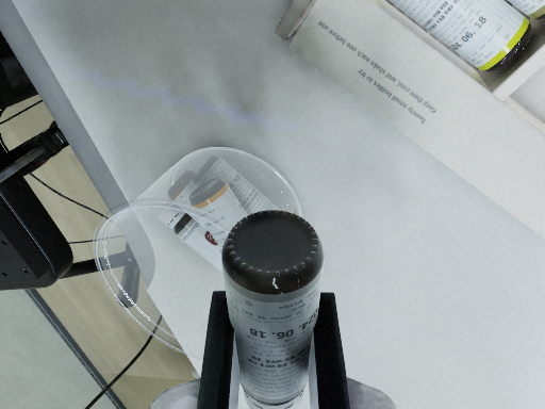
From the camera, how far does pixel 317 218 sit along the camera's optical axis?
268mm

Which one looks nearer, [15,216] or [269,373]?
[269,373]

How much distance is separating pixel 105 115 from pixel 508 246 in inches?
10.41

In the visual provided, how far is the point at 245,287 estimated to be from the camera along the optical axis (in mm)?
88

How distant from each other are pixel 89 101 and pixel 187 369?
5.858 ft

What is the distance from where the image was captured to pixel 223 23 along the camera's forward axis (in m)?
0.217

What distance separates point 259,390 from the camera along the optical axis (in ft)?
0.392

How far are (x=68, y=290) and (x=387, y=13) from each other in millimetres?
1923

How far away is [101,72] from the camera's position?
257mm

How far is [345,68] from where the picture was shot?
0.599 feet

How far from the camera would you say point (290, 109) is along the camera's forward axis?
0.760 ft

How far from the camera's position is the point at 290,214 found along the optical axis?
99mm

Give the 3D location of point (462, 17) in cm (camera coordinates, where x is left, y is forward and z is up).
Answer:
(-7.4, 16.0, 7.3)

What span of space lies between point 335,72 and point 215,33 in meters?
0.077

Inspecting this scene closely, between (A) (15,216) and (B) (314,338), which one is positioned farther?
(A) (15,216)

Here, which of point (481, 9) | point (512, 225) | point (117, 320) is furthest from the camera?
point (117, 320)

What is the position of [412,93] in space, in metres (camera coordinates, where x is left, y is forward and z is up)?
(-0.061, 0.180, 0.049)

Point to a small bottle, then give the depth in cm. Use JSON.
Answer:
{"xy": [287, 294], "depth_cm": 8.8}
